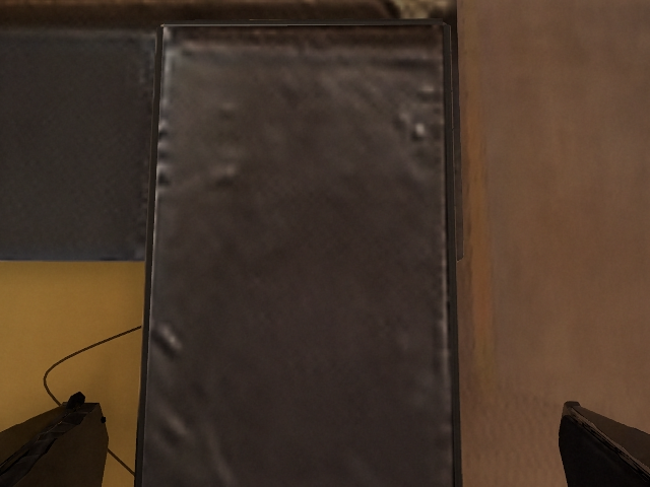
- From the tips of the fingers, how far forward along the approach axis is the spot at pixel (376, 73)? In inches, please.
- 0.6 in
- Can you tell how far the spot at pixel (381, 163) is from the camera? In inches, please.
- 3.2 in
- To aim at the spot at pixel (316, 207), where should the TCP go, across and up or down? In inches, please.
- Left 0.1 in and up 1.1 in
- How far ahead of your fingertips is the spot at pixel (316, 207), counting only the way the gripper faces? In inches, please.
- 0.2 in
